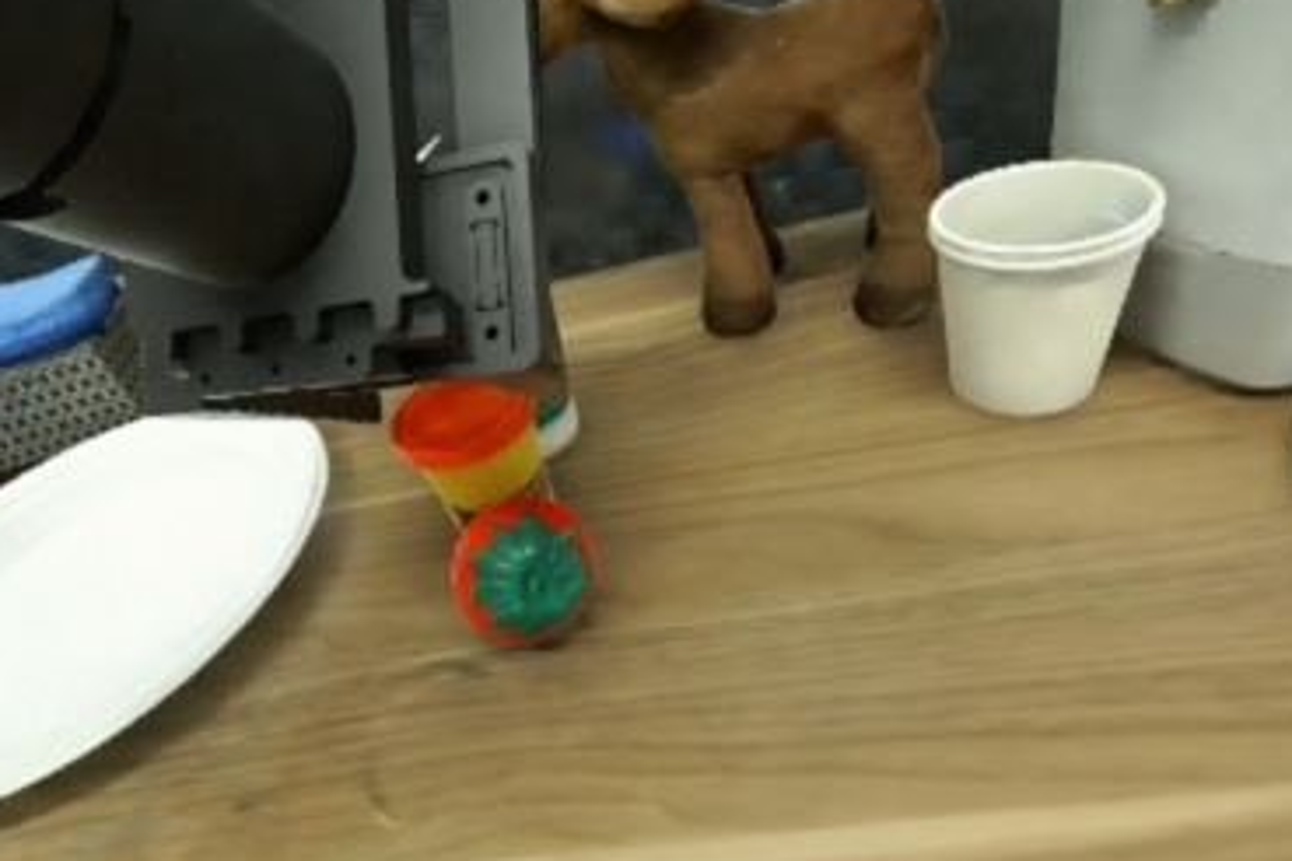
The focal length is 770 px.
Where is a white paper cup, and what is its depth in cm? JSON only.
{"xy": [1034, 327], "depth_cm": 23.6}
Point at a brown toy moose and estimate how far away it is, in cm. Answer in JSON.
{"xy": [684, 71], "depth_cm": 29.2}
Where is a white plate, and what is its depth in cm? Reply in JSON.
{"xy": [15, 617], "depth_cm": 32.7}
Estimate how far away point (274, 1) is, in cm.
16.6
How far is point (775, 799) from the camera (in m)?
0.188
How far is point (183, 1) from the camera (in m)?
0.118
